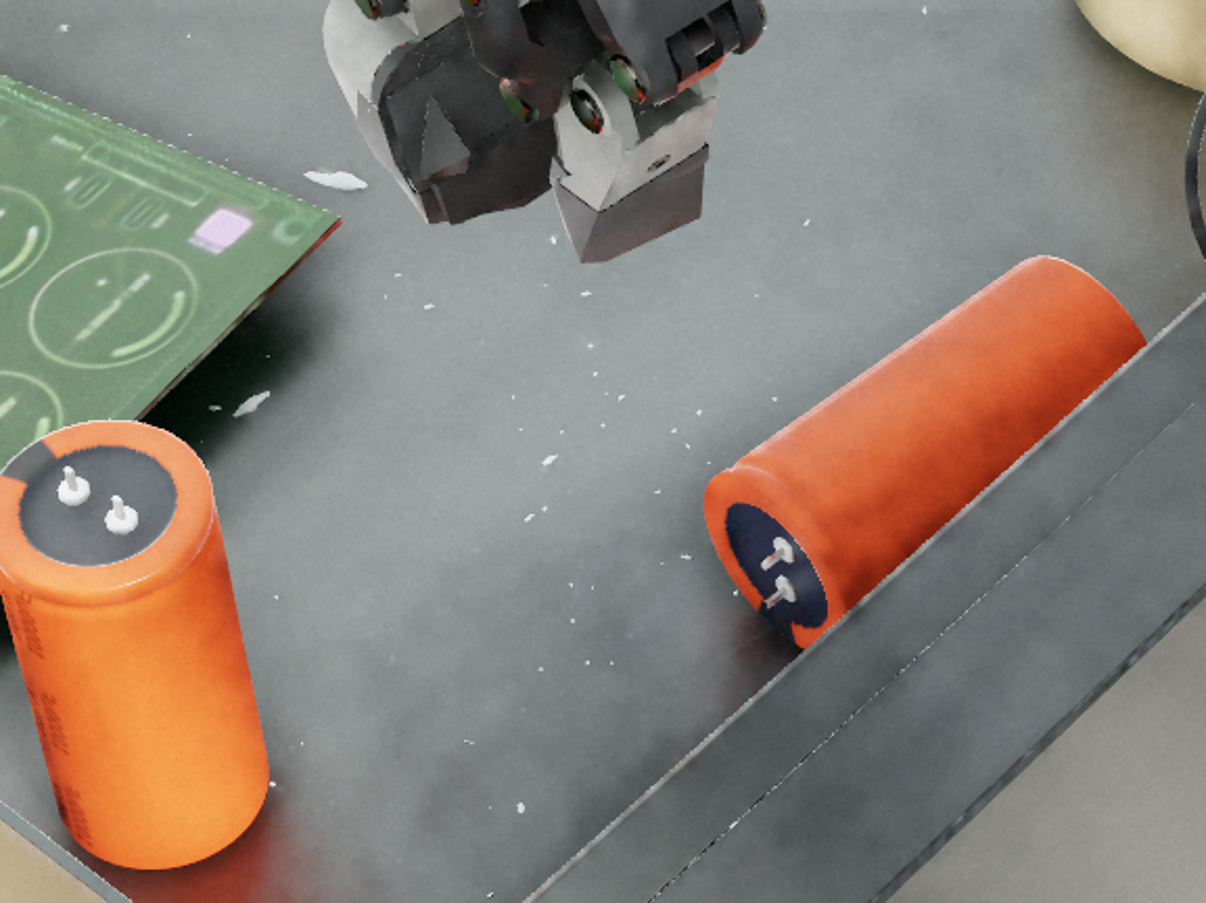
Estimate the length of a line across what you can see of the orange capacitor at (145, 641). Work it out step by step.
Physical size ≈ 3.5 cm
Endpoints: (21, 672), (238, 618)
Size in pixels = sqrt((238 - 21)^2 + (672 - 618)^2) = 224 px
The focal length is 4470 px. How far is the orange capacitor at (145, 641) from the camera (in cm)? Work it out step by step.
Distance = focal length * physical size / size in pixels = 4470 * 3.5 / 224 = 69.8 cm
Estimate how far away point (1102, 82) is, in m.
0.821
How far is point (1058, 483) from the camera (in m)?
0.647
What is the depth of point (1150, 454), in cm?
64.7
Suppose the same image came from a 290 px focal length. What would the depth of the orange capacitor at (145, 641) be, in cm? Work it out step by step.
Distance = focal length * physical size / size in pixels = 290 * 3.5 / 224 = 4.5 cm
